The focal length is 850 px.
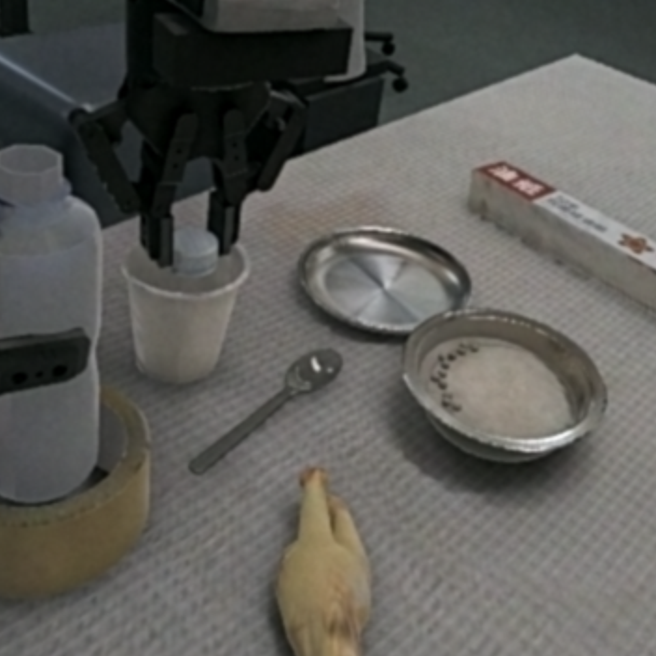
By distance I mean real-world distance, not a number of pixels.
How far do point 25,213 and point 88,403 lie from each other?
107 mm

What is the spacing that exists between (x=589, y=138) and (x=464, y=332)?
494 millimetres

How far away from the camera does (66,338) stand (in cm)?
38.2

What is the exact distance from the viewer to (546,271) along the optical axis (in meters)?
0.73

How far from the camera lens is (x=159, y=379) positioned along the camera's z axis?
573mm

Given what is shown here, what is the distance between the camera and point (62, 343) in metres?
0.38

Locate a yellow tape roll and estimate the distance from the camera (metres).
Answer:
(64, 552), 0.434 metres

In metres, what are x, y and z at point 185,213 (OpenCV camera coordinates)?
(-0.119, -0.099, 0.738)

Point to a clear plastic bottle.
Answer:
(34, 258)

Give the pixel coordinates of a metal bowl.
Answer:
[576,368]

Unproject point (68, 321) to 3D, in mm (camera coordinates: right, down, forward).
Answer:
(-109, -5, 383)

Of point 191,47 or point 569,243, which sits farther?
point 569,243

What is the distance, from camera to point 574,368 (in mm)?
578

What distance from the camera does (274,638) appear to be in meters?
0.44

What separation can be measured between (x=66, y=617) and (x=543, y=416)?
0.29m

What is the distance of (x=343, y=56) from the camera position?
16.28 inches

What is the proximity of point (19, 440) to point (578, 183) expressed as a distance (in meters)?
0.65

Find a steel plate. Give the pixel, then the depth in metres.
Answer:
(410, 267), 0.710 metres

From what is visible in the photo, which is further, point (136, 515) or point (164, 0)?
point (136, 515)

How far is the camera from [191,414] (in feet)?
1.82

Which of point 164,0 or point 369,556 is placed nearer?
point 164,0
